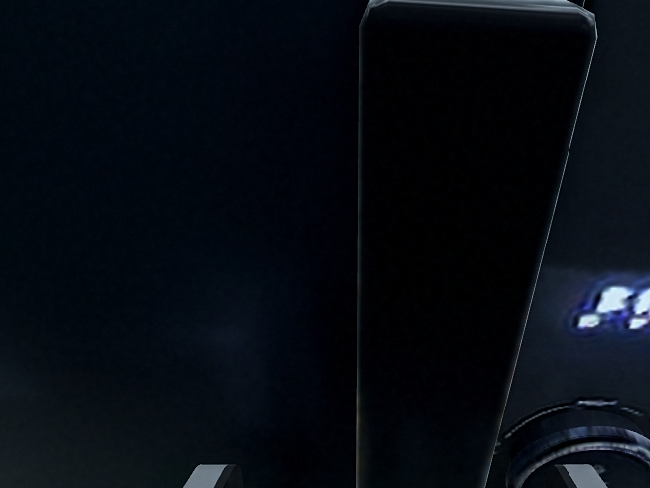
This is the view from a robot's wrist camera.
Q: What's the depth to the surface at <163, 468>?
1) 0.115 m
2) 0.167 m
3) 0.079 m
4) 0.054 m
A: 2
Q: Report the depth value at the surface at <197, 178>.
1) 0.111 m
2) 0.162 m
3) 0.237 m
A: 1
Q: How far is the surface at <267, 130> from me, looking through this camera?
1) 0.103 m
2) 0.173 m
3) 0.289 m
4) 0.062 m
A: 1
